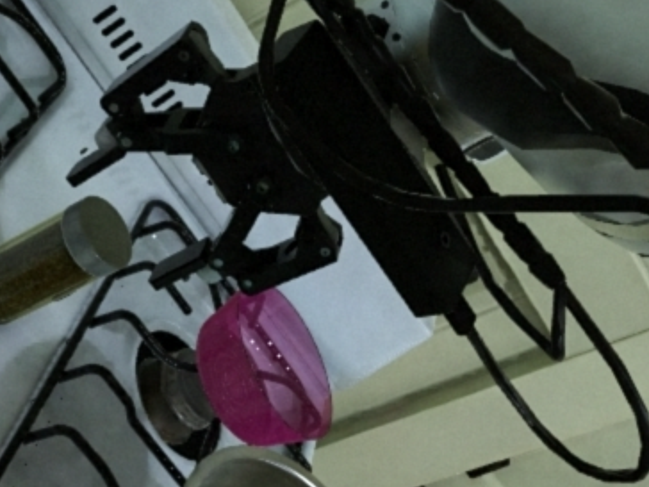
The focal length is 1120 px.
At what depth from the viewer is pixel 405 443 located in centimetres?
109.4

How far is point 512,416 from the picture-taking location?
41.54 inches

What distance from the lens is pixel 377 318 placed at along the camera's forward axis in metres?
0.952

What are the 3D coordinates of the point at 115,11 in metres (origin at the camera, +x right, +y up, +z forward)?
(-0.156, 0.172, 0.824)

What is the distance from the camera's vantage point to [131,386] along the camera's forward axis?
0.769 metres

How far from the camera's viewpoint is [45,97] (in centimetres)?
76.9

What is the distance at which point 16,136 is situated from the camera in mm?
727

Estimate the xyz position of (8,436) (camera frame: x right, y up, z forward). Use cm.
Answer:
(-17.7, -10.8, 61.3)

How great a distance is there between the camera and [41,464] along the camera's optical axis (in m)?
0.662

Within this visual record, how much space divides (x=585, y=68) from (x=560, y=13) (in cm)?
1.9

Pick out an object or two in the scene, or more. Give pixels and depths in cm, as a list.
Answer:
- spice container [56,273]: 60.0 cm
- pink bowl [266,338]: 82.7 cm

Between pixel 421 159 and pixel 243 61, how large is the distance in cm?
40.3

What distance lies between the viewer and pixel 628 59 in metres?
0.340
